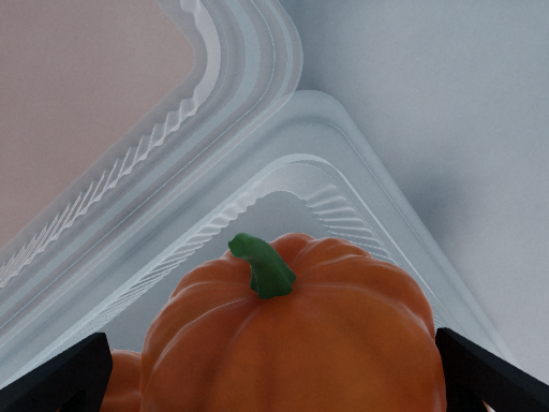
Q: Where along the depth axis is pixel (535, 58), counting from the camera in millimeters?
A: 126 mm
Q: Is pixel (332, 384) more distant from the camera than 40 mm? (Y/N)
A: Y
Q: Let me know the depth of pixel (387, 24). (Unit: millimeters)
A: 115 mm
